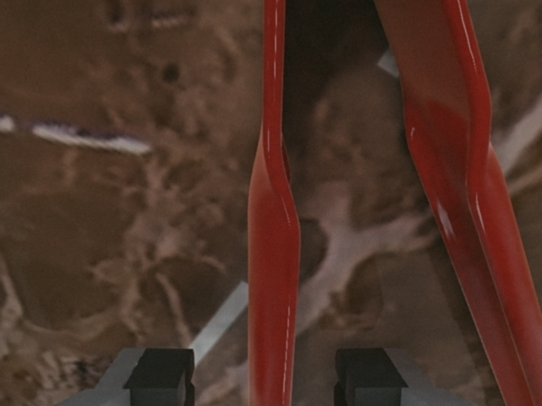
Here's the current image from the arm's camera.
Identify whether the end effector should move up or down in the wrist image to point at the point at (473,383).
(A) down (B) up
(A) down
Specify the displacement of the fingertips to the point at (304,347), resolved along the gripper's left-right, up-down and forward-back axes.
10 millimeters right, 3 millimeters up and 7 millimeters forward.
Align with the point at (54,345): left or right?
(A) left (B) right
(A) left
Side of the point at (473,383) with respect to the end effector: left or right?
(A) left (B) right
(B) right
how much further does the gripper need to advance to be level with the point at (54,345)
7 millimeters.
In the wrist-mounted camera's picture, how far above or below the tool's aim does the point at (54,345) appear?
4 millimeters up.
